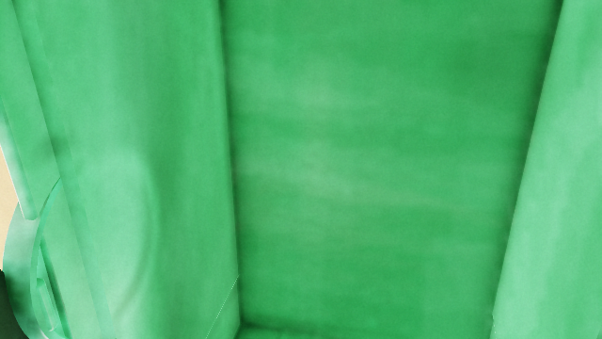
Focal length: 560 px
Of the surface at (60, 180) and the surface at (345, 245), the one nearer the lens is the surface at (60, 180).
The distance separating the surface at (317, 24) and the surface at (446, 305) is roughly 7.5 cm.
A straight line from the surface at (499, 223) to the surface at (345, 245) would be 3.6 cm long.
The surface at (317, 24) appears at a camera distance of 10.9 cm.
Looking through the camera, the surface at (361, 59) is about 11.1 cm away.
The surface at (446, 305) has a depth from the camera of 13.7 cm.
